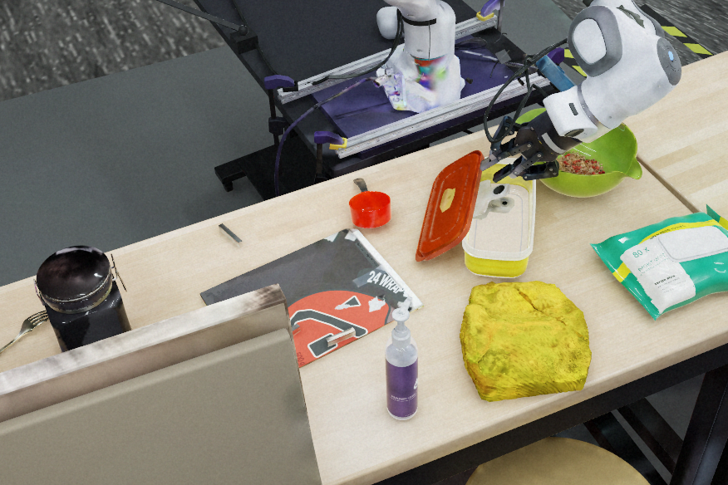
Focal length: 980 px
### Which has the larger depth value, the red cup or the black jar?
red cup

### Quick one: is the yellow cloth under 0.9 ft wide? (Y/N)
Y

